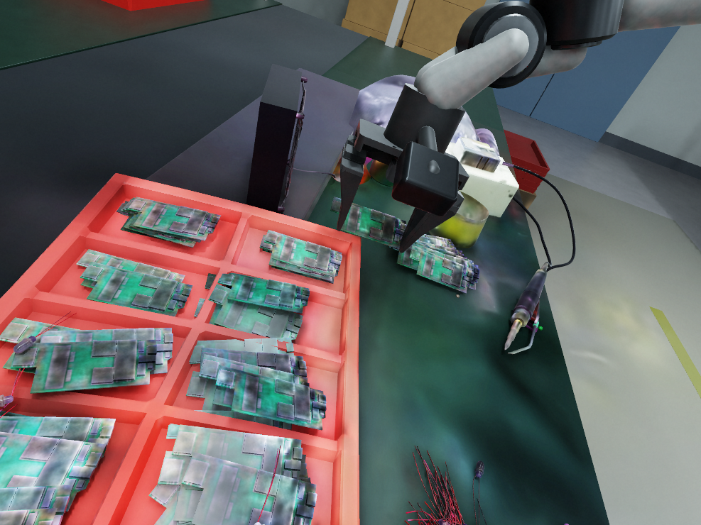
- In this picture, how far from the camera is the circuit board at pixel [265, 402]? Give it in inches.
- 11.2 inches
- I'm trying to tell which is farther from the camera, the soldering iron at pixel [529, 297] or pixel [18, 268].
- The soldering iron at pixel [529, 297]
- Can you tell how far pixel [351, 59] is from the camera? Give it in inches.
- 47.4 inches
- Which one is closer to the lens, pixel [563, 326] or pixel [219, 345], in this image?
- Pixel [219, 345]
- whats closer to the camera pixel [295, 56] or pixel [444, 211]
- Pixel [444, 211]
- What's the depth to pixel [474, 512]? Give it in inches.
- 11.9 inches
